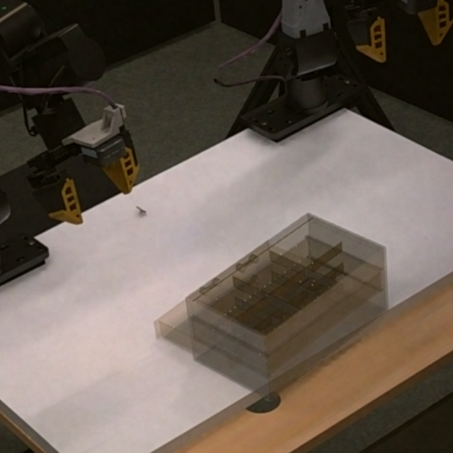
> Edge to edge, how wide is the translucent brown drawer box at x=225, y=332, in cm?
about 17 cm
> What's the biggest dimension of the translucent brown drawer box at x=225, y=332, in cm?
about 27 cm
